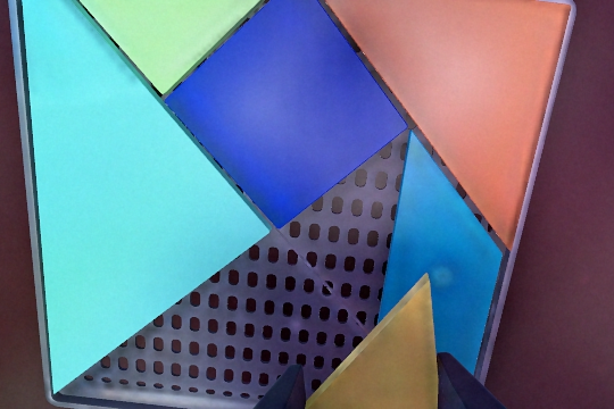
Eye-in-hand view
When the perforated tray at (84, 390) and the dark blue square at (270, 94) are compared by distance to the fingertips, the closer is the dark blue square.
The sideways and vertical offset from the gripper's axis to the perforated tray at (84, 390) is 9.8 cm left and 3.7 cm down.
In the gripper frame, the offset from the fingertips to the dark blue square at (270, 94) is 2.7 cm left, 6.3 cm up and 3.8 cm forward.
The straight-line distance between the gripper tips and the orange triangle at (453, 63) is 8.4 cm.
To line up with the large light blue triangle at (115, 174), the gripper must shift left.
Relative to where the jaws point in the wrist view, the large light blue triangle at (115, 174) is 4.1 cm up.
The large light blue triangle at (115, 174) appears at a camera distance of 12.7 cm.
